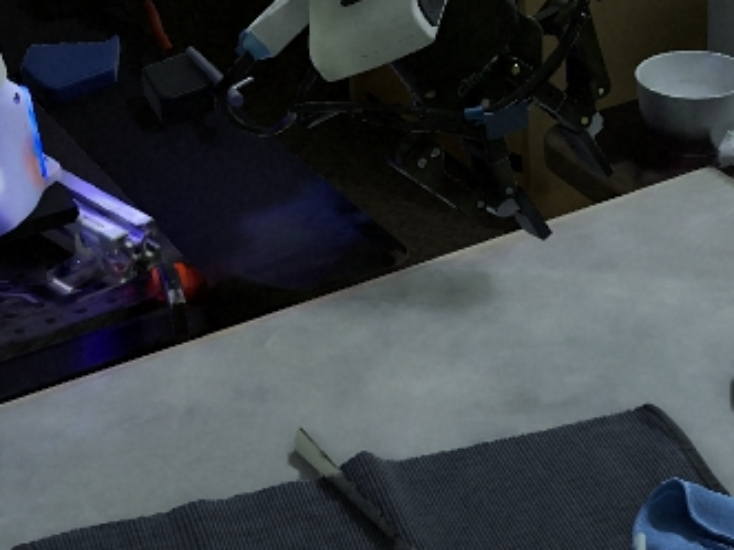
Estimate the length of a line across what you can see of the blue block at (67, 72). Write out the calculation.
True size ≈ 9.3 cm
Opposite edges: (22, 77), (116, 67)
Size in pixels = √((116 − 22)² + (77 − 67)²) = 95 px
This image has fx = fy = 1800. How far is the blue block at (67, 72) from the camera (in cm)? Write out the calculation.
Distance from the camera = focal length × true size / size in pixels = 1800 × 9.3 / 95 = 176.2 cm
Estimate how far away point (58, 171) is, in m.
1.44
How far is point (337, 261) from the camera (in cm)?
141.1
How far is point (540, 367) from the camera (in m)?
1.22
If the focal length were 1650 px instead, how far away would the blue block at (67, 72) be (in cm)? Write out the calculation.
Distance from the camera = focal length × true size / size in pixels = 1650 × 9.3 / 95 = 161.5 cm
